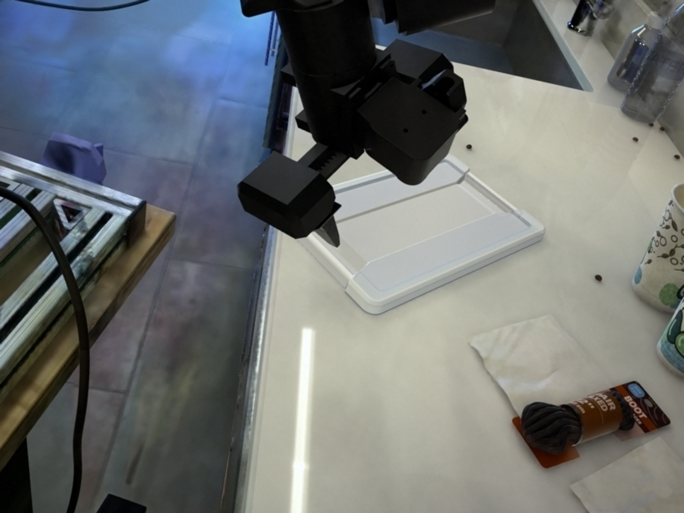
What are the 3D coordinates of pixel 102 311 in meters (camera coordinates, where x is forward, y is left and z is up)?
(0.646, 0.225, -0.051)

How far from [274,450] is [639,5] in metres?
1.104

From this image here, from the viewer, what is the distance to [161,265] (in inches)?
72.41

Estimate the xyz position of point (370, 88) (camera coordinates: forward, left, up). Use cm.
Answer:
(45.0, -1.9, 11.0)

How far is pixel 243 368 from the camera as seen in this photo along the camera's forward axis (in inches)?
25.03

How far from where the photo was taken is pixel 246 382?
602mm

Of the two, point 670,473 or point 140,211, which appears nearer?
point 670,473

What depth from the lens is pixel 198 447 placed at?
4.773 ft

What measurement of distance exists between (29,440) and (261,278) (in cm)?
94.0

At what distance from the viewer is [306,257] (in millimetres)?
659

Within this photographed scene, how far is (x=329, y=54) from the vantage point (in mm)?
418

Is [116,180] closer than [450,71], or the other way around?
[450,71]

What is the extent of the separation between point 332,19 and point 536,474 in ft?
1.197

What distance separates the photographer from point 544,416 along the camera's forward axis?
538 mm

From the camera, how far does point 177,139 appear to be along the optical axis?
2308 millimetres

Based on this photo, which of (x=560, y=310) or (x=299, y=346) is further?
(x=560, y=310)
